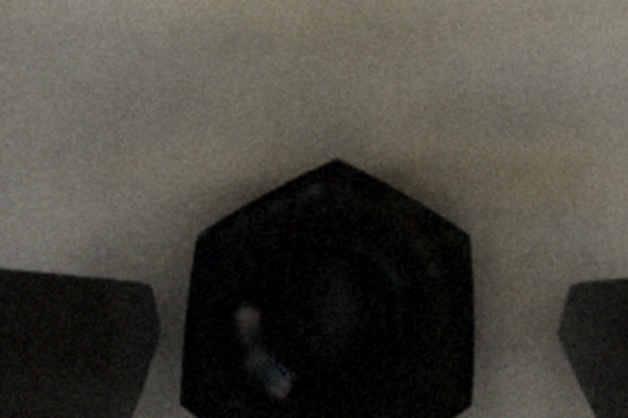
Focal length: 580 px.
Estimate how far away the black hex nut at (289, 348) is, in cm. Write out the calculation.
Actual span ≈ 5.1 cm
Edge pixels: (188, 410), (469, 241)
Apparent span = √((469 − 188)² + (410 − 241)²) = 328 px
Depth = focal length × actual span / apparent span = 580 × 5.1 / 328 = 9.0 cm
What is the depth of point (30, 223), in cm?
11.5
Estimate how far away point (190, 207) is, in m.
0.116
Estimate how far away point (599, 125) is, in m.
0.120
